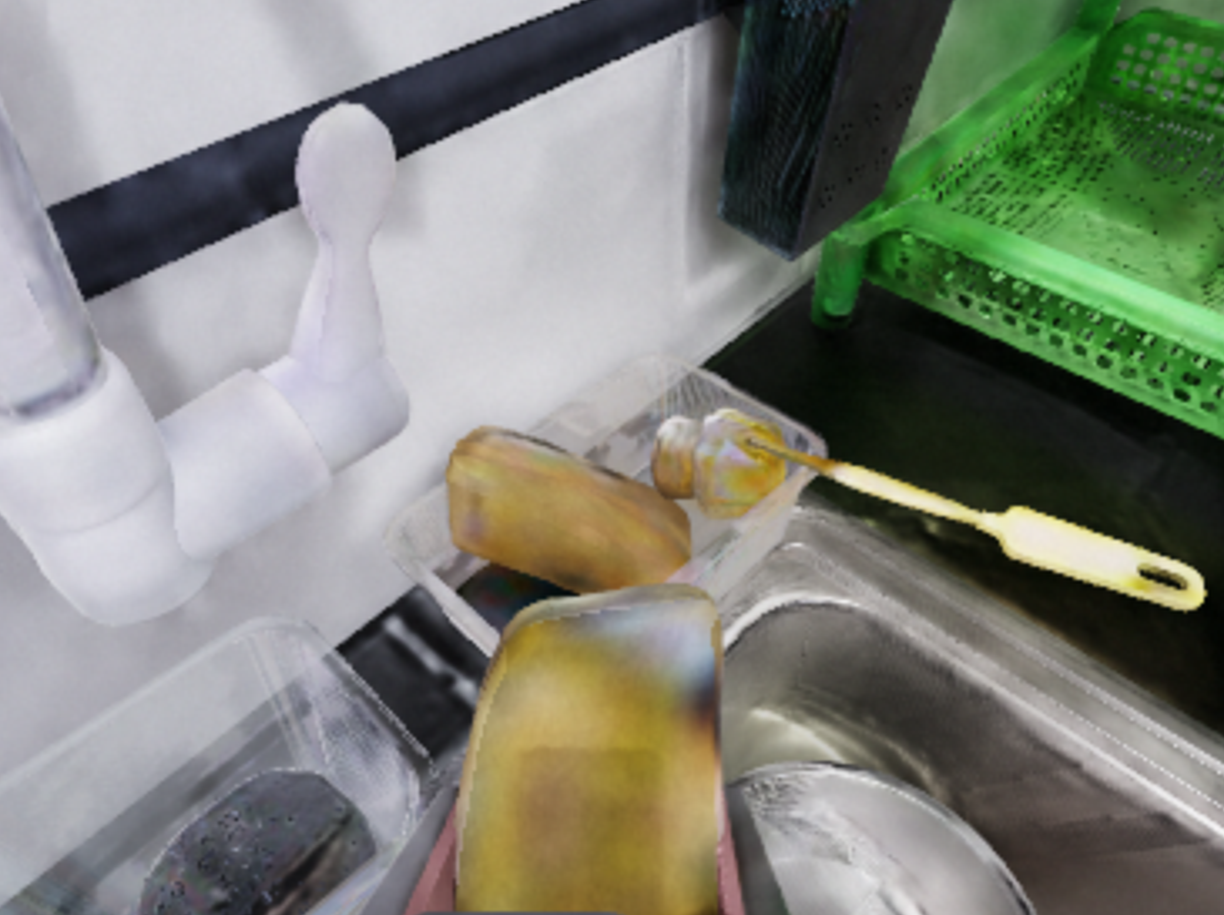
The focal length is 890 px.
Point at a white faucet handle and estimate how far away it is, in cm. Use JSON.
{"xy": [333, 186], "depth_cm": 18.9}
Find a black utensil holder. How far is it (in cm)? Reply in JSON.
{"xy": [843, 65], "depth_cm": 33.1}
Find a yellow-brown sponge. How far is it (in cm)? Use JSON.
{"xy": [551, 511], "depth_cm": 35.1}
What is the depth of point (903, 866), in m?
0.464
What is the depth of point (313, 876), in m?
0.289
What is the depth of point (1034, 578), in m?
0.415
